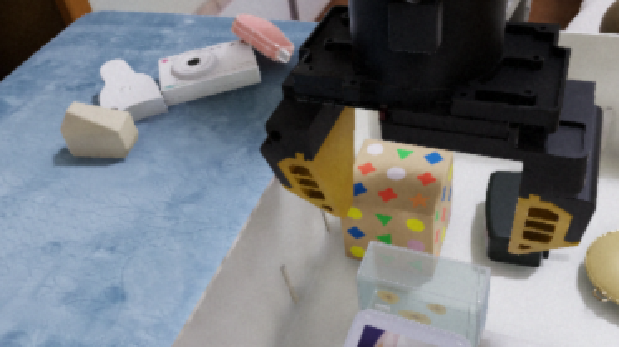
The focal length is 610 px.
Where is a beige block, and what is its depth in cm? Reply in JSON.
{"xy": [113, 140], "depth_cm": 50.5}
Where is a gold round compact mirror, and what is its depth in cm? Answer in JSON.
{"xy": [613, 269], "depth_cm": 33.2}
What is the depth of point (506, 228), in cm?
35.8
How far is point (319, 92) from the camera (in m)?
0.24
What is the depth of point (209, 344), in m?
0.29
